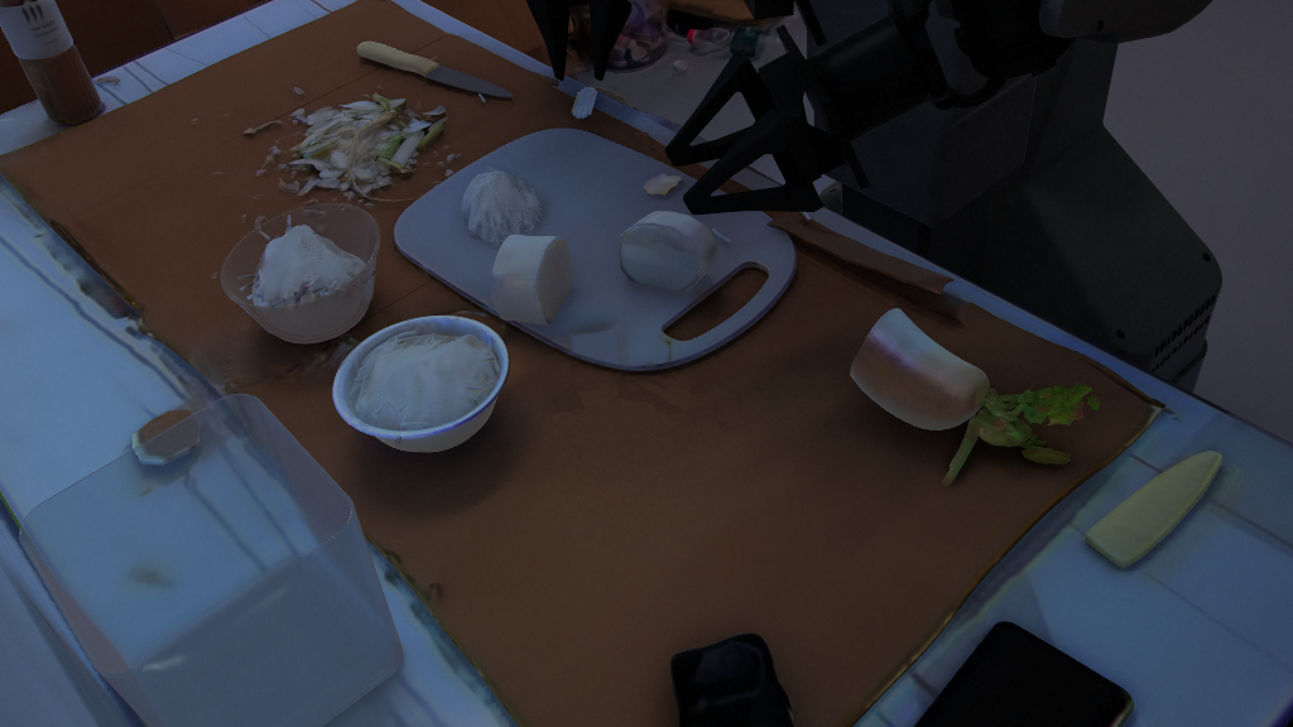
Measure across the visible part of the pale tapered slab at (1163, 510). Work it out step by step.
Actual size ~ 3.0 cm
Edge pixels: (1143, 486), (1176, 526)
Apparent size = sqrt((1176 - 1143)**2 + (526 - 486)**2) = 52 px
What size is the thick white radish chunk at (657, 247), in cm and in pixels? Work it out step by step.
Actual size ~ 7.1 cm
Edge pixels: (620, 239), (715, 261)
Apparent size = sqrt((715 - 620)**2 + (261 - 239)**2) = 98 px
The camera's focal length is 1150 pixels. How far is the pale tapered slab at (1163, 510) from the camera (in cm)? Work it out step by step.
Distance = focal length * actual size / apparent size = 1150 * 3.0 / 52 = 66.3 cm
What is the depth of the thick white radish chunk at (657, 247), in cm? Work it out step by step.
Distance = focal length * actual size / apparent size = 1150 * 7.1 / 98 = 83.3 cm
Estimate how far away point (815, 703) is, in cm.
59.8
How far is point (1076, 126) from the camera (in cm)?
133.6
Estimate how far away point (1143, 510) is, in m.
0.661
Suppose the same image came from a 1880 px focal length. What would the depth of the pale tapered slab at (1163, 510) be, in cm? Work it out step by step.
Distance = focal length * actual size / apparent size = 1880 * 3.0 / 52 = 108.5 cm
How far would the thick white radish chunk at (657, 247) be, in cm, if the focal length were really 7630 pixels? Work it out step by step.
Distance = focal length * actual size / apparent size = 7630 * 7.1 / 98 = 552.8 cm
